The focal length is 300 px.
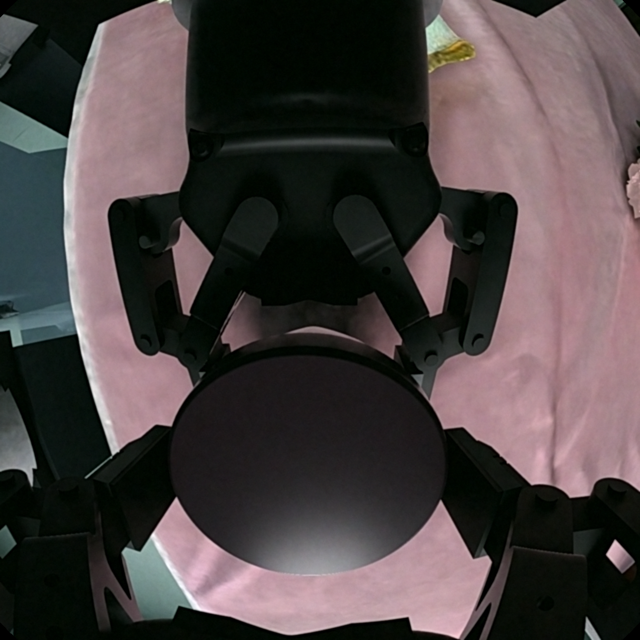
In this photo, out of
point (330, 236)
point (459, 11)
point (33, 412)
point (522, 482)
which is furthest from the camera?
point (33, 412)

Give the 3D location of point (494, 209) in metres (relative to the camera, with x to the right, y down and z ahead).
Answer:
(0.055, -0.035, 0.080)

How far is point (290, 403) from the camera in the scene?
0.226 ft

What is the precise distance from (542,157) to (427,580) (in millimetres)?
335

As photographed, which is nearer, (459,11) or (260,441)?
(260,441)

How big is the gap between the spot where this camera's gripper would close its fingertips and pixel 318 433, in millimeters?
26

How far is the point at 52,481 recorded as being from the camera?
0.172 meters

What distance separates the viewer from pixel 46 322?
41.5 cm

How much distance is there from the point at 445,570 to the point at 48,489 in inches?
10.77

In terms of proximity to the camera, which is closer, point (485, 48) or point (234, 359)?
point (234, 359)

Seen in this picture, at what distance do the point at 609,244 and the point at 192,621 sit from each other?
0.286 m

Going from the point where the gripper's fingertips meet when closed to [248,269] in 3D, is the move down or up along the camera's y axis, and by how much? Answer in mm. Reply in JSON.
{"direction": "up", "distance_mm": 57}

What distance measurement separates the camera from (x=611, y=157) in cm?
14.4

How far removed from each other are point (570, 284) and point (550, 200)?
0.189ft

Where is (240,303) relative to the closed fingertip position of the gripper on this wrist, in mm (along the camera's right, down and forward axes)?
(-38, -52, 67)

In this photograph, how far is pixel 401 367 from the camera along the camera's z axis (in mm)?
80

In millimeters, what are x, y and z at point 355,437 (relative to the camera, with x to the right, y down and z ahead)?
(9, 29, 70)

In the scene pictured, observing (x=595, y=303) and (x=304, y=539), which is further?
(x=595, y=303)

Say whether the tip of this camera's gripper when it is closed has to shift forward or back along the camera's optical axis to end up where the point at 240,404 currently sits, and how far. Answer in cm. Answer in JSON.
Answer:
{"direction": "back", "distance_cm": 2.2}

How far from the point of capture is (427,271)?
0.510ft

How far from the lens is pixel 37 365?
186 millimetres

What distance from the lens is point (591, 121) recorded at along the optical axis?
0.141 meters

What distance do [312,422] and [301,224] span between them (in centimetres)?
5.5

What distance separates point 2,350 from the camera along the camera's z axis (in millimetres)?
153

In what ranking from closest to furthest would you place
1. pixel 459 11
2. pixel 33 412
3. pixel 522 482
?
pixel 522 482
pixel 459 11
pixel 33 412

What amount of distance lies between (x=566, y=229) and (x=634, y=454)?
25.4 centimetres

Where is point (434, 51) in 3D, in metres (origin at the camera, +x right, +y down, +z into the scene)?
(0.069, -0.161, 0.122)
